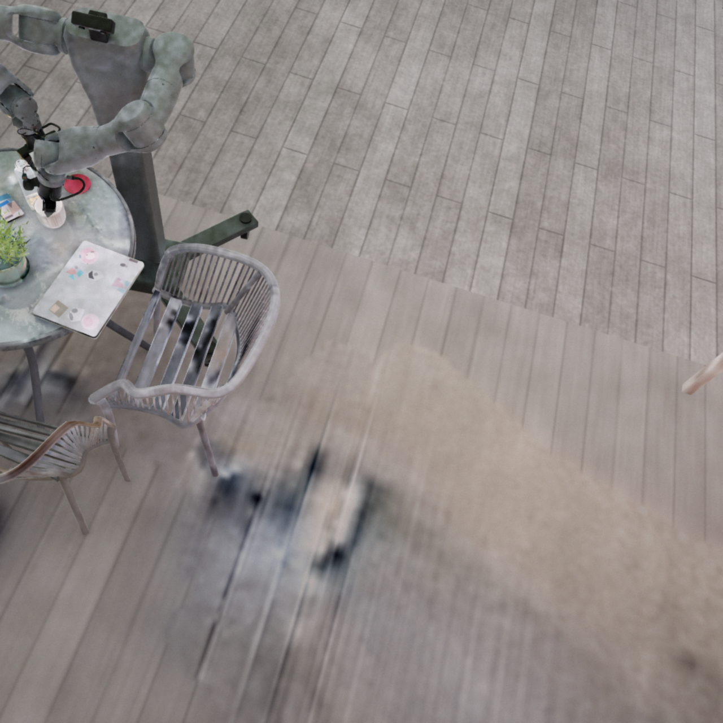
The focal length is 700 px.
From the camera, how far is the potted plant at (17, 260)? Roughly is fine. It's about 213 centimeters away.
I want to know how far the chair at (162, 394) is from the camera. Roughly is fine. About 211 centimeters.
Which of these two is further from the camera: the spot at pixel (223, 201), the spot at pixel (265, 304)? The spot at pixel (223, 201) sits farther back.
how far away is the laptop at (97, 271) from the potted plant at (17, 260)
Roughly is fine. Approximately 23 centimeters.
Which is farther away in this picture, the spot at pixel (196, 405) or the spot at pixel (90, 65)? The farther one is the spot at pixel (196, 405).
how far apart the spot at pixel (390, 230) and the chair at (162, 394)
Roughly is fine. roughly 172 centimeters
